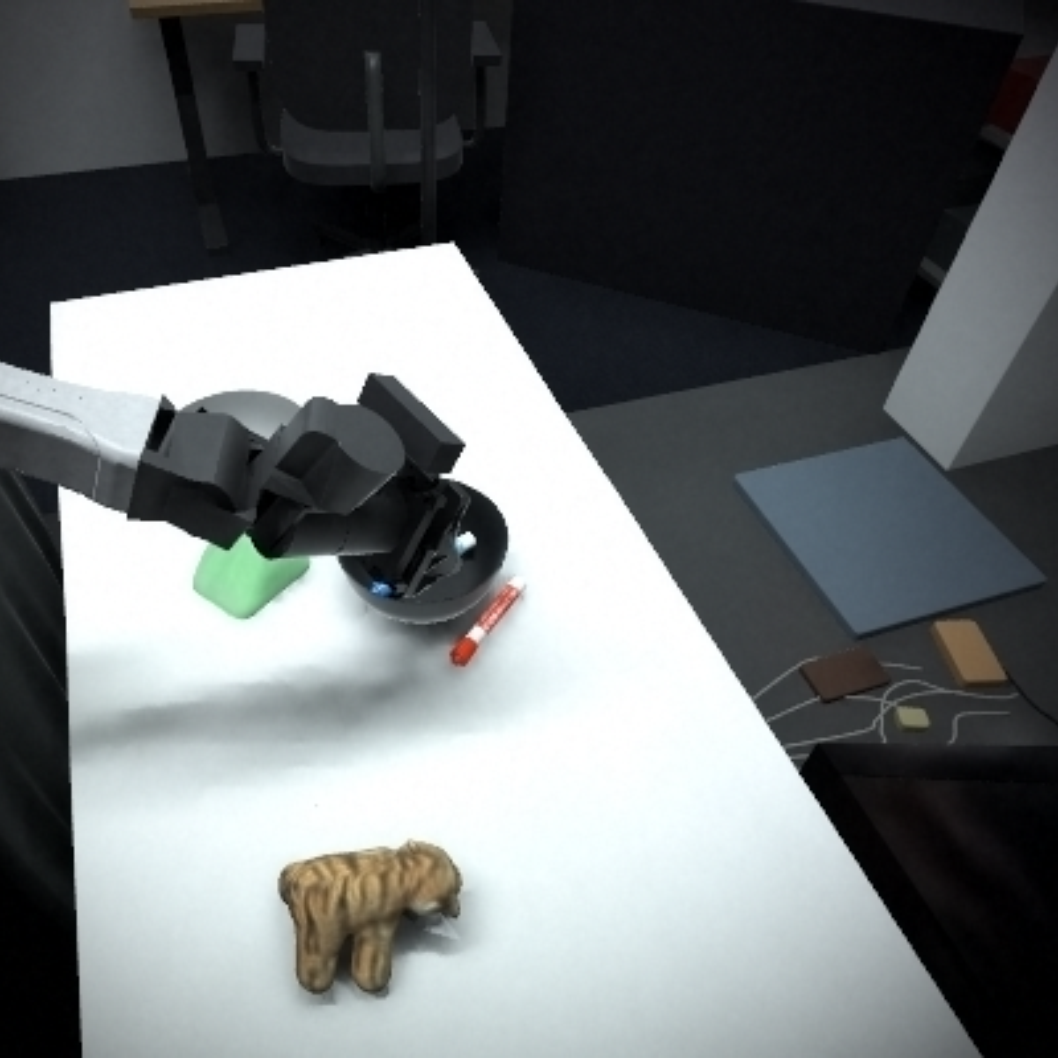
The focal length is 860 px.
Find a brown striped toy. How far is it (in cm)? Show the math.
Location: (413, 871)
Endpoints: (296, 934), (460, 903)
Span in the image = √((460 - 296)² + (934 - 903)²) = 167 px
Actual span ≈ 11.7 cm
Distance = focal length × actual span / span in the image = 860 × 11.7 / 167 = 60.3 cm
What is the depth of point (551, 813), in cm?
72.4
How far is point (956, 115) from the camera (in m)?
2.022
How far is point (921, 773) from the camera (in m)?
1.240
